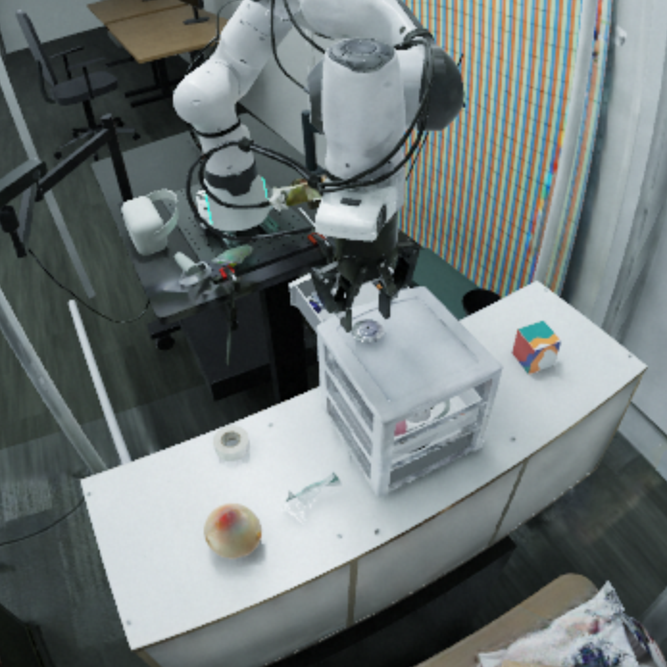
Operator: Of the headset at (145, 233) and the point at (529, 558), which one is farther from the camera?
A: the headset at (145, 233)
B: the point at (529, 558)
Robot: B
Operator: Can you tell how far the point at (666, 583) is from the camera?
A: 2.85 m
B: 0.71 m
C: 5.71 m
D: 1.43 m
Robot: D
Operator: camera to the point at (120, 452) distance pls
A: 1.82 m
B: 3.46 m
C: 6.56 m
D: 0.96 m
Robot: A
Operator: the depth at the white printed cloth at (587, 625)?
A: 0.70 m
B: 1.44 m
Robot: A
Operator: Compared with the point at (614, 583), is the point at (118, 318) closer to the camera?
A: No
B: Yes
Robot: A
